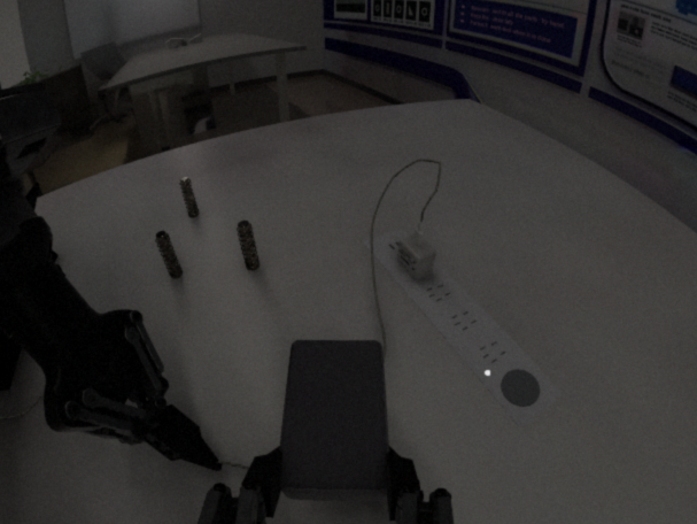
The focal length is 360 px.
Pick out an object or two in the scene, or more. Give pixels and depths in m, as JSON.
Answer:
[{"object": "white charger plug", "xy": [415, 257], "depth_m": 0.346}, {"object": "small grey box", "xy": [345, 430], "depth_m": 0.178}]

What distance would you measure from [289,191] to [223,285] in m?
0.199

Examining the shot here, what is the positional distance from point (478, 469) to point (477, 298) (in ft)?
0.581

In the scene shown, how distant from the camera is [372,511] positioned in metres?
0.199

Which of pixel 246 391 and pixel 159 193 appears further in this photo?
pixel 159 193

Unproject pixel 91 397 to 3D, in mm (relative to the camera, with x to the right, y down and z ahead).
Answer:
(-133, 70, 141)

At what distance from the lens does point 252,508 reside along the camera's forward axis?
0.346 ft

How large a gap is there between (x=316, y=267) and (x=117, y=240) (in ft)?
0.959

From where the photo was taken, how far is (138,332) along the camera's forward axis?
0.191 metres

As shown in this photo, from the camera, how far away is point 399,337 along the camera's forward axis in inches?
12.35

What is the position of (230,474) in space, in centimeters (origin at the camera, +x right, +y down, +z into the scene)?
(-8.6, 15.4, 21.7)

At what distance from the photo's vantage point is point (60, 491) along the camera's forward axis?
0.587ft

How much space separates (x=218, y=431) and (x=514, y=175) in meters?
0.576

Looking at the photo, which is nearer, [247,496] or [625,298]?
[247,496]

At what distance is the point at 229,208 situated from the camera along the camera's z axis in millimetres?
475

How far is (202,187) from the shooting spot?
523 millimetres

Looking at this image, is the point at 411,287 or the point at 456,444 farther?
the point at 411,287

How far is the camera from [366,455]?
16.7cm
